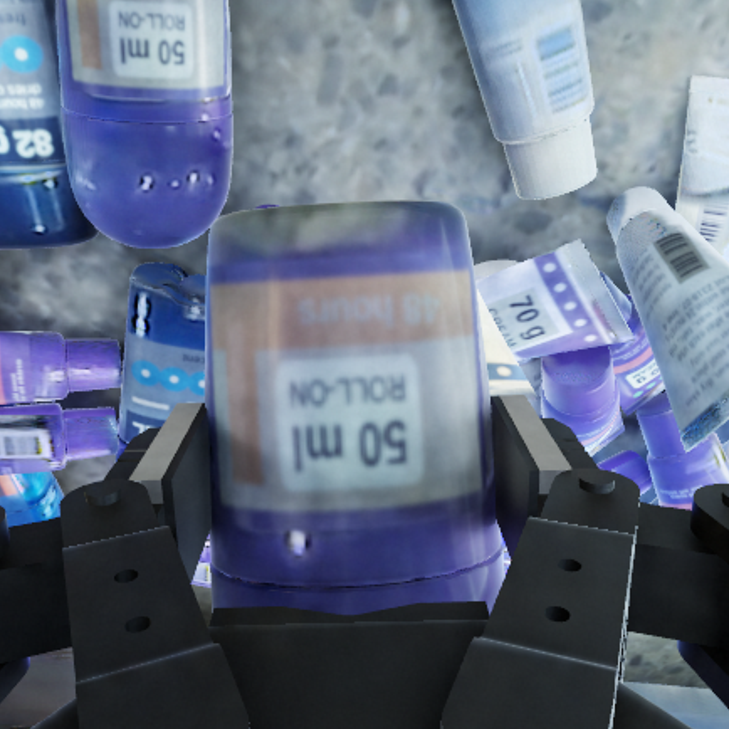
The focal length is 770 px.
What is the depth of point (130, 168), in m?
0.260
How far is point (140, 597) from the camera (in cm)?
7.8
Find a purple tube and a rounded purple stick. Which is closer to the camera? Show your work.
Purple tube: pixel (69, 437), depth ~ 33.5 cm
Rounded purple stick: pixel (338, 330), depth ~ 13.3 cm
Compare the depths: 13.3 < 33.5
Closer to the camera: rounded purple stick
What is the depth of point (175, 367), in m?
0.326
